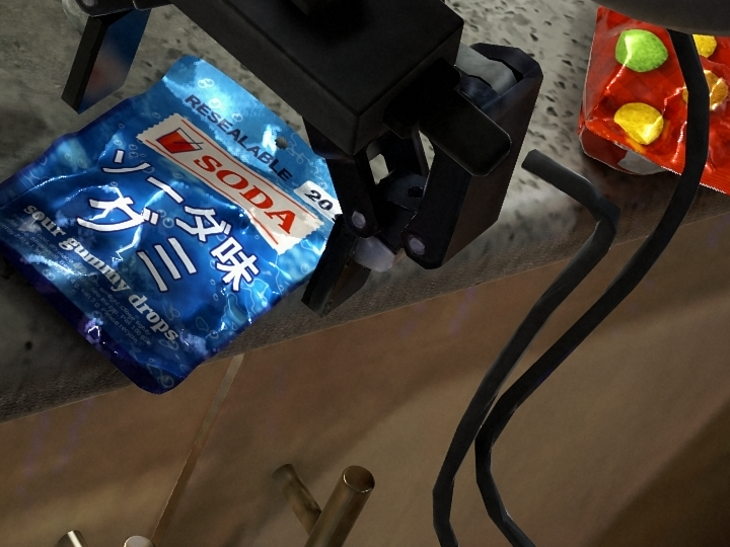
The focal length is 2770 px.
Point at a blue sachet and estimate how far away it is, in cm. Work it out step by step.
Pixel: (155, 250)
Opposite edges: (88, 123), (250, 324)
Span in pixels = sqrt((250 - 88)^2 + (324 - 123)^2) = 258 px
Physical span ≈ 7.8 cm
Depth = focal length * physical span / span in pixels = 2770 * 7.8 / 258 = 83.7 cm
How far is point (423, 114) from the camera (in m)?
0.60
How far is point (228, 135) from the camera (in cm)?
83.3
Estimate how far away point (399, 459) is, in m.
1.03
